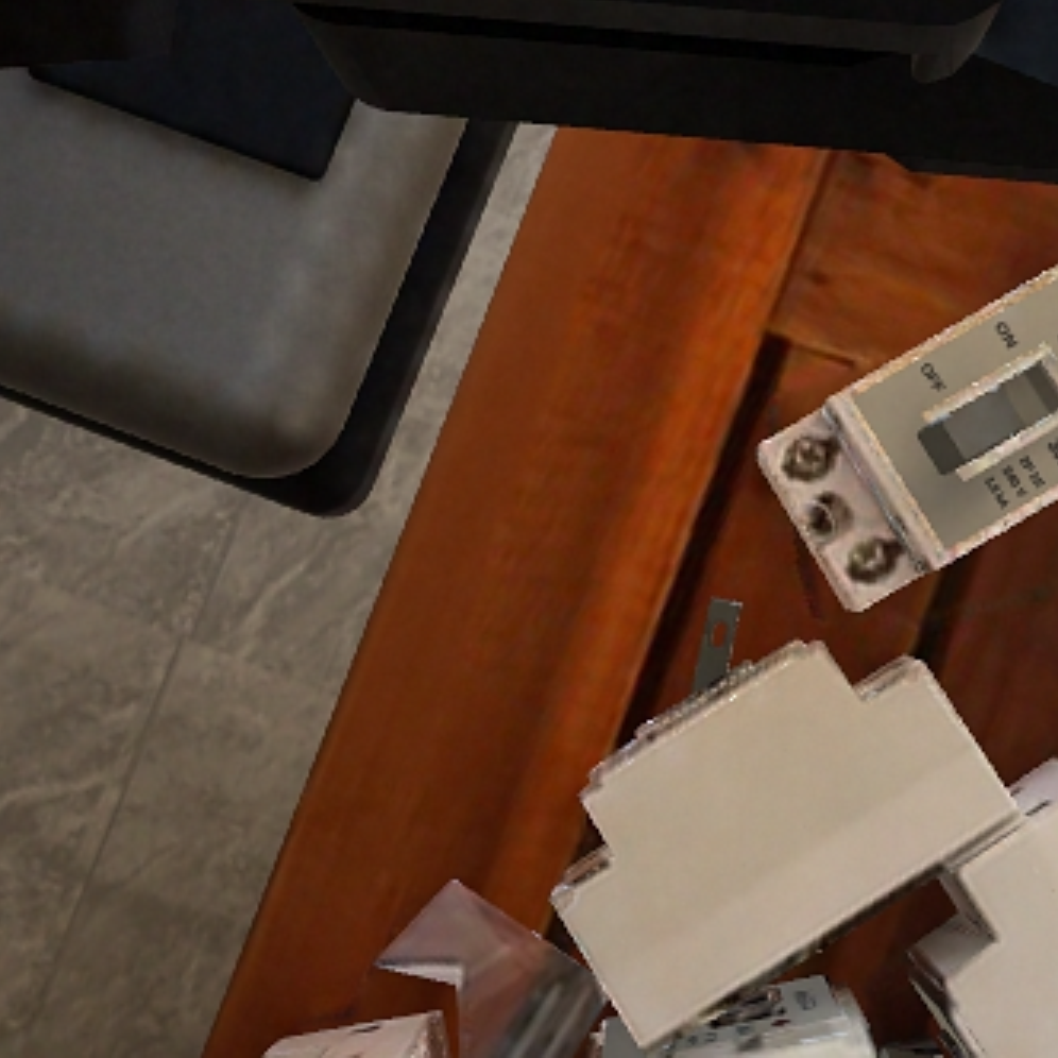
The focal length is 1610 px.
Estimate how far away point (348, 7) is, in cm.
12.0
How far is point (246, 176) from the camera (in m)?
0.74
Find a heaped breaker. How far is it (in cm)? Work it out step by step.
Location: (839, 772)
Opposite edges: (557, 907), (930, 671)
Size in the image = sqrt((930 - 557)^2 + (907 - 671)^2) = 441 px
Actual size ≈ 7.9 cm
Distance from the camera = focal length * actual size / size in the image = 1610 * 7.9 / 441 = 28.8 cm
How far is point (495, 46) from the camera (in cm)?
12.5
